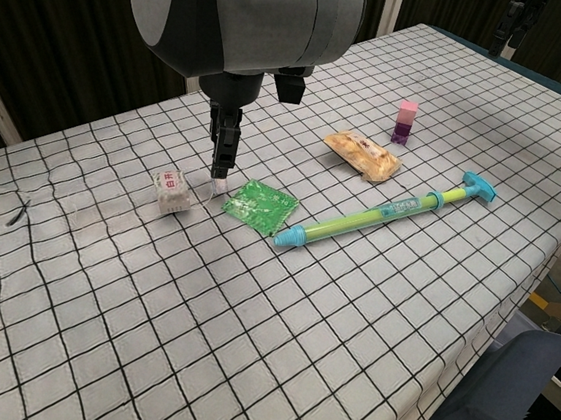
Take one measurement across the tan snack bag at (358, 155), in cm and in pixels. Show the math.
Actual size: about 13.9 cm
Opposite edges: (326, 136), (390, 174)
Size in pixels = sqrt((390 - 326)^2 + (174 - 136)^2) = 74 px
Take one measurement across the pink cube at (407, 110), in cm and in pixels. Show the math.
Actual size: about 4.5 cm
Opposite edges: (404, 123), (410, 102)
Size in pixels = sqrt((410 - 404)^2 + (123 - 102)^2) = 22 px
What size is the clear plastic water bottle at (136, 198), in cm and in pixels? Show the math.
Actual size: about 20.7 cm
Opposite edges: (68, 209), (216, 186)
Size in pixels = sqrt((216 - 68)^2 + (209 - 186)^2) = 150 px
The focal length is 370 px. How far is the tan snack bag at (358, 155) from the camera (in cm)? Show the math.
Distance from the camera = focal length * actual size / size in pixels = 370 * 13.9 / 74 = 69.5 cm
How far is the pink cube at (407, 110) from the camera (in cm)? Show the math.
Distance from the camera = focal length * actual size / size in pixels = 370 * 4.5 / 22 = 75.7 cm
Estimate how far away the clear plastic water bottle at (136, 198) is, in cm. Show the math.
Distance from the camera = focal length * actual size / size in pixels = 370 * 20.7 / 150 = 51.1 cm
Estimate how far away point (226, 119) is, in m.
0.436
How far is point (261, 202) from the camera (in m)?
0.596
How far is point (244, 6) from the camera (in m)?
0.231
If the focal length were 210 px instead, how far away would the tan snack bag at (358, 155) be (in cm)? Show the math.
Distance from the camera = focal length * actual size / size in pixels = 210 * 13.9 / 74 = 39.4 cm
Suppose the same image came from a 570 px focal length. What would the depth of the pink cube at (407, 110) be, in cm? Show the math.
Distance from the camera = focal length * actual size / size in pixels = 570 * 4.5 / 22 = 116.6 cm
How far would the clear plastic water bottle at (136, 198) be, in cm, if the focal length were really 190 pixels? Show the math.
Distance from the camera = focal length * actual size / size in pixels = 190 * 20.7 / 150 = 26.2 cm
